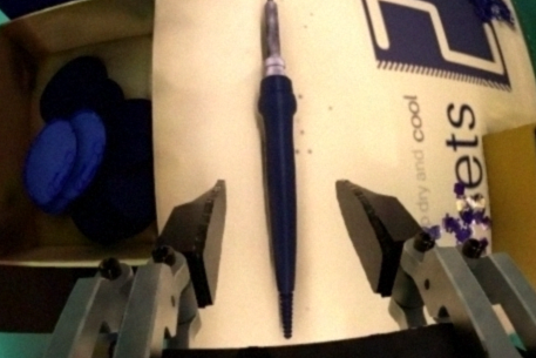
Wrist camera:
<question>Do I correct left or right to get aligned with the spot at pixel (486, 150)?</question>
<answer>Right</answer>
<question>Are you pointing at the dark blue soldering iron at (275, 108) closely enough that the miss is under 44 millimetres? True or false?</question>
<answer>True</answer>
<question>how far forward must the claw go to be level with the dark blue soldering iron at (275, 108)
Answer in mm.</question>
<answer>42 millimetres</answer>
<question>How far forward, along the gripper's axis, is the spot at pixel (45, 25) from the tips of the jaws? Answer in mm.</question>
<answer>140 millimetres</answer>
<question>How far must you still advance to be level with the spot at pixel (486, 150)? Answer in mm.</question>
<answer>77 millimetres</answer>
<question>Should you shift left or right to be lined up with the spot at pixel (77, 163)?</question>
<answer>Left</answer>
<question>If we only count the gripper's forward direction, how far is the spot at pixel (77, 163) from the fingertips? Answer in mm.</question>
<answer>105 millimetres</answer>
